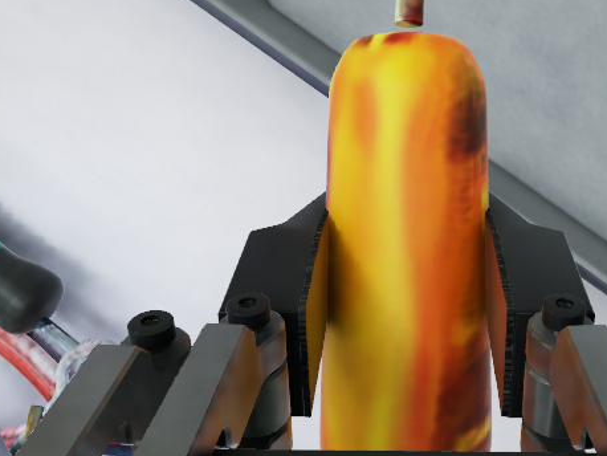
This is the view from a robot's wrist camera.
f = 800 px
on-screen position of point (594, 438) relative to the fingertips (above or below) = Below
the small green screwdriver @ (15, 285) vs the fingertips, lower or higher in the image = Lower
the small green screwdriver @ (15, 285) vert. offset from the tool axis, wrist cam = Down: 5 cm
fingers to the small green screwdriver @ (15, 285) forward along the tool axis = 4 cm
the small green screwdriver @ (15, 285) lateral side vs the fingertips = Left
